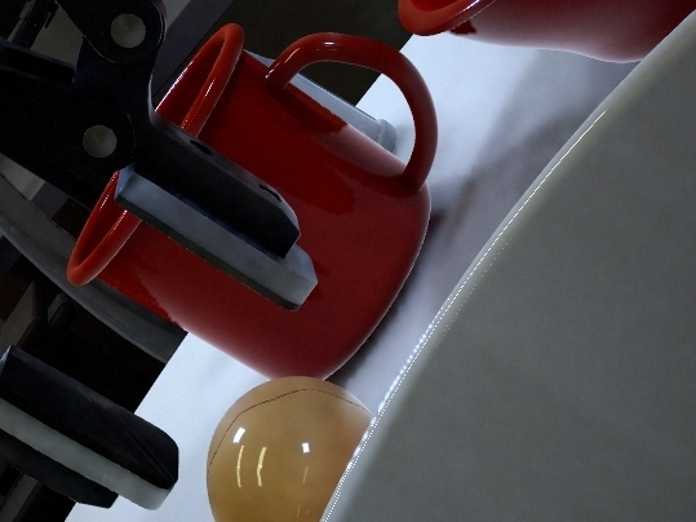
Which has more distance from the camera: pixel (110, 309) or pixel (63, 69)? Pixel (110, 309)
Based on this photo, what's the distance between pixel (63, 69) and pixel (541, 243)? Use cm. 16.9cm
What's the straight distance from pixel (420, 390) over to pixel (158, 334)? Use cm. 139.1cm
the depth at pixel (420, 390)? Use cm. 10.1cm
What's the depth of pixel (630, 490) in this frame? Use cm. 10.6cm
